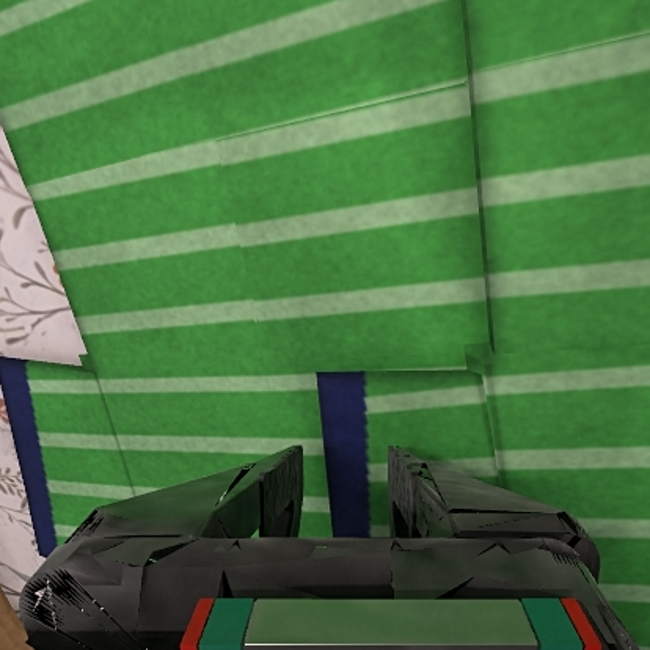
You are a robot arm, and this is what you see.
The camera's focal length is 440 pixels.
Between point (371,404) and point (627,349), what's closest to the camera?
Point (627,349)
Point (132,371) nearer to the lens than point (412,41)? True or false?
False
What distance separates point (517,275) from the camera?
Roughly 11.7 centimetres
